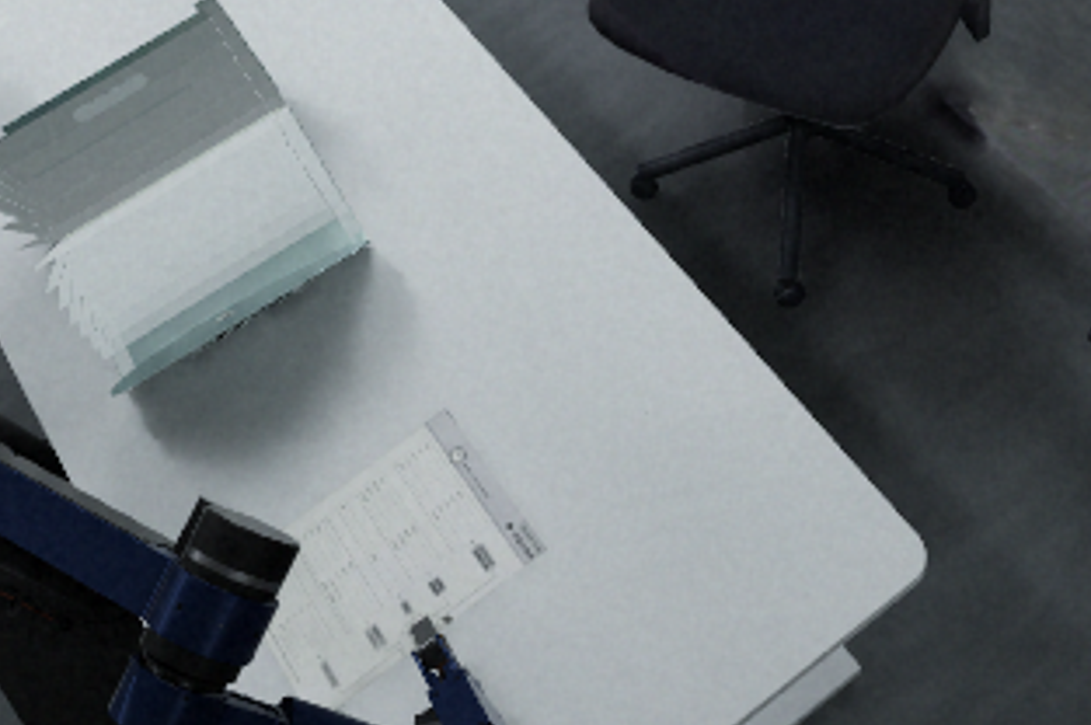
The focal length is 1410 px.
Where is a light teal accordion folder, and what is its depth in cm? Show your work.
Location: (200, 231)
Opposite edges: (91, 76), (240, 325)
Size in the image = √((240 - 91)² + (325 - 76)²) = 290 px
Actual size ≈ 33.5 cm
Depth = focal length · actual size / size in the image = 1410 · 33.5 / 290 = 162.9 cm
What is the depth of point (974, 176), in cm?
250.9
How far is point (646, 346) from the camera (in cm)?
158.9
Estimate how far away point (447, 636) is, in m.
1.469
